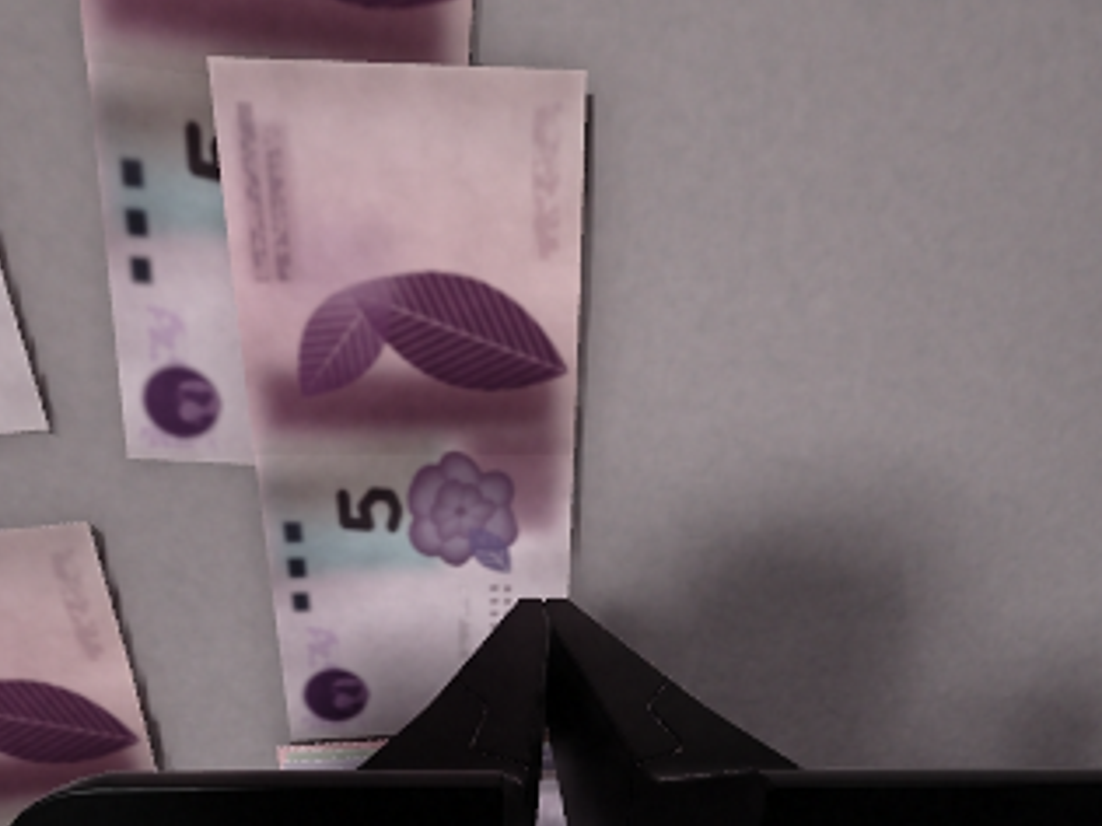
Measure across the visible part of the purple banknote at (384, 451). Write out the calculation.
True span ≈ 13.5 cm
Opposite edges: (376, 734), (397, 63)
Apparent span = √((397 - 376)² + (734 - 63)²) = 671 px
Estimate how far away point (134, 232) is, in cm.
11.3
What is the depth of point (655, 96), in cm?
11.5
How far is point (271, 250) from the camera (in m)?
0.11
